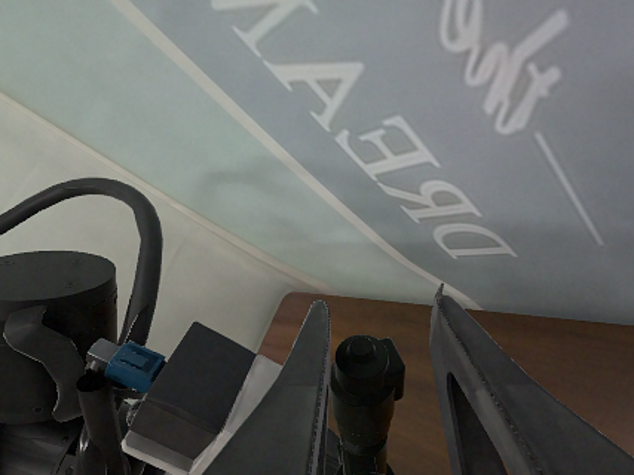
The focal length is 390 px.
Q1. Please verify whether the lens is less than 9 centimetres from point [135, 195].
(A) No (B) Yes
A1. (A) No

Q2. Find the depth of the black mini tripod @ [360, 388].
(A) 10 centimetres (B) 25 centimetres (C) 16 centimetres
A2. (A) 10 centimetres

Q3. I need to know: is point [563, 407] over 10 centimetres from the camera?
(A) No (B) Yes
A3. (A) No

